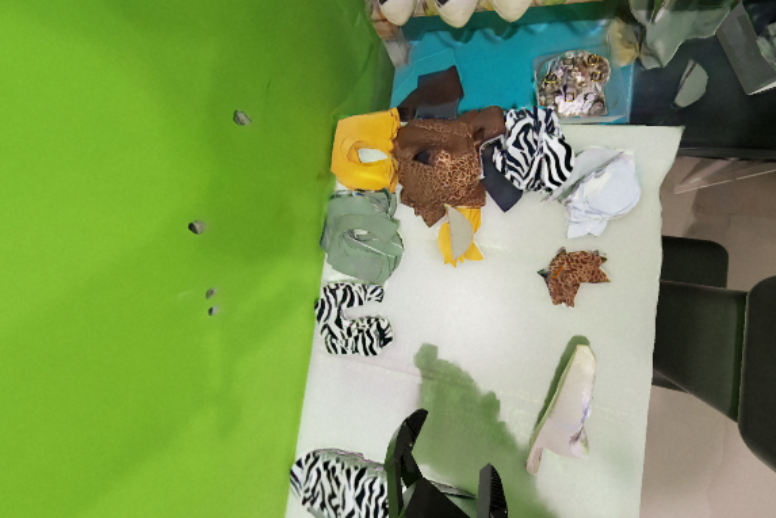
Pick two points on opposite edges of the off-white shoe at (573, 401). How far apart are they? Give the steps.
Physical span ~ 17.5 cm
Edges: (558, 455), (590, 347)
Span in pixels = sqrt((590 - 558)**2 + (455 - 347)**2) = 113 px
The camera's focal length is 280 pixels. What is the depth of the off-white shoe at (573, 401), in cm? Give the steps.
Distance = focal length * physical span / span in pixels = 280 * 17.5 / 113 = 43.4 cm
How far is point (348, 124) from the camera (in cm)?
58.5
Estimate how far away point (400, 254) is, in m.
0.563
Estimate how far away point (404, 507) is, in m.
0.271
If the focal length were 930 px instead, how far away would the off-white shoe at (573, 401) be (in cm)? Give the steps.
Distance = focal length * physical span / span in pixels = 930 * 17.5 / 113 = 144.0 cm
